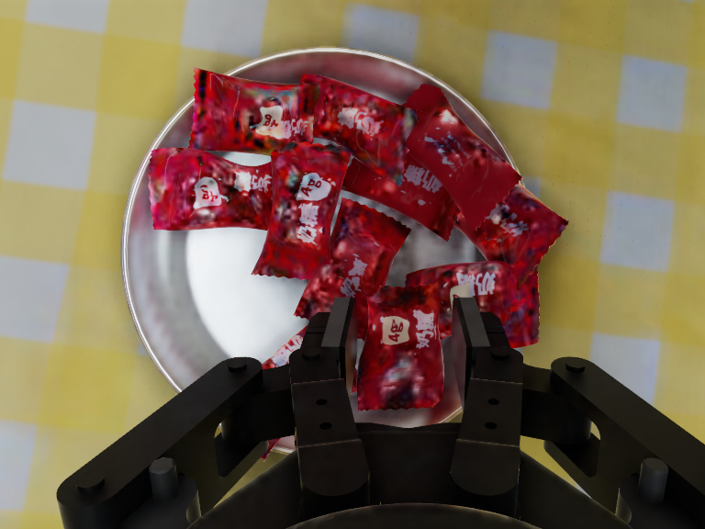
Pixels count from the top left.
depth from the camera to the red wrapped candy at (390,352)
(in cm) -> 21.3 cm
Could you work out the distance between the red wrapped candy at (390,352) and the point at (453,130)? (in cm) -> 7.7 cm
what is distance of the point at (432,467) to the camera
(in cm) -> 12.9 cm
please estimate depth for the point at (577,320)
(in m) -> 0.241 m
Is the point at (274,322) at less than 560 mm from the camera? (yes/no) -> Yes
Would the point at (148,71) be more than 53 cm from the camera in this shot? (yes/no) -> No
